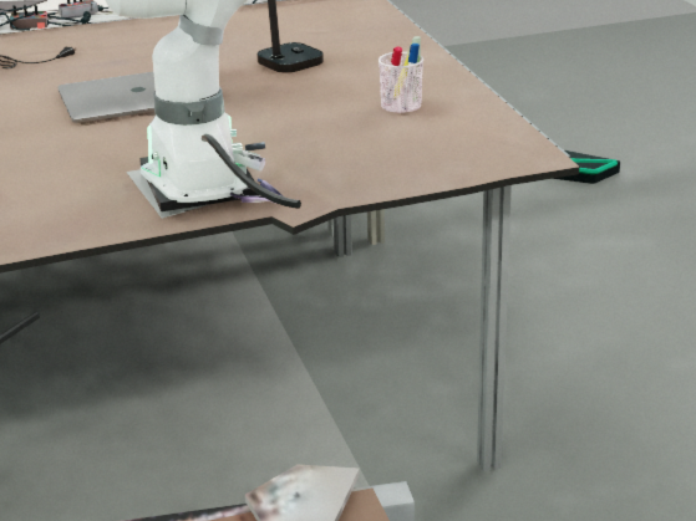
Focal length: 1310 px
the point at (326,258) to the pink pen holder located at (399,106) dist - 3.4 feet
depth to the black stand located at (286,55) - 9.4 feet
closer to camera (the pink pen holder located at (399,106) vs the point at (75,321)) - the pink pen holder located at (399,106)
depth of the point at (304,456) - 9.2 feet
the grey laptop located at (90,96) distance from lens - 8.8 feet
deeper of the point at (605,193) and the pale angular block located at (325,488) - the point at (605,193)
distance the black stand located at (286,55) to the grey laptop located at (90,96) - 1.5 feet
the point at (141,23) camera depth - 10.4 feet
